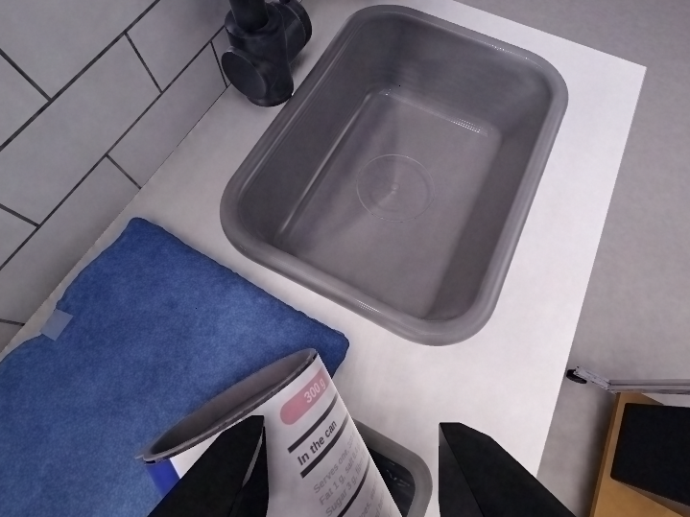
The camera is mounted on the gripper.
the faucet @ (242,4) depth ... 0.183 m.
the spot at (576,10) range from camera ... 1.313 m.
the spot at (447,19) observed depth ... 0.278 m.
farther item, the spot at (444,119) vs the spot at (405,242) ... The spot at (444,119).
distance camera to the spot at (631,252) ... 0.953 m.
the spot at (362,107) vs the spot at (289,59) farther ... The spot at (362,107).
